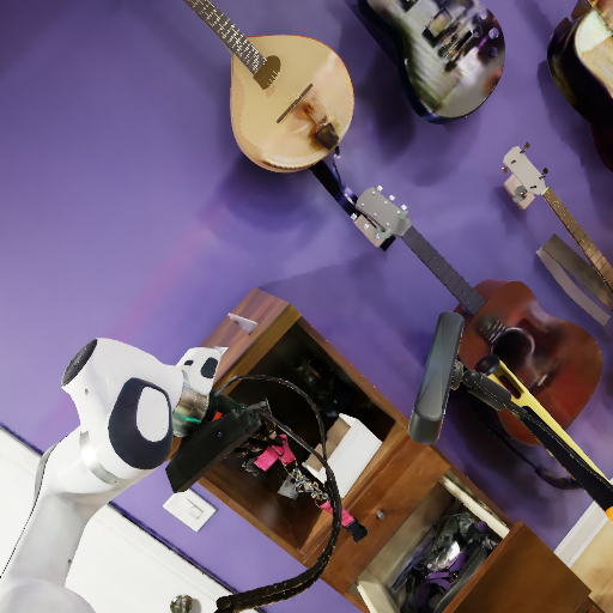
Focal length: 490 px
How far away does the crumpled plastic bag @ column 469, row 536 sit from the point where this was shot in feet? Number only. 3.5
2ft: is the surface at column 260, row 390 farther than that from the camera? Return a boolean. True
is the pink collar @ column 266, row 462 closer than 5ft to the camera
Return a boolean. True
Which one's further back, the surface at column 299, row 123 or the surface at column 546, row 308? surface at column 546, row 308
Please report the distance between the lens and the purple strap @ column 430, row 578. Answer in feet. Number only. 3.6
Based on this photo, what's the distance between the purple strap @ column 430, row 578 and the pink collar @ column 266, row 462 in feet? Number only. 1.9
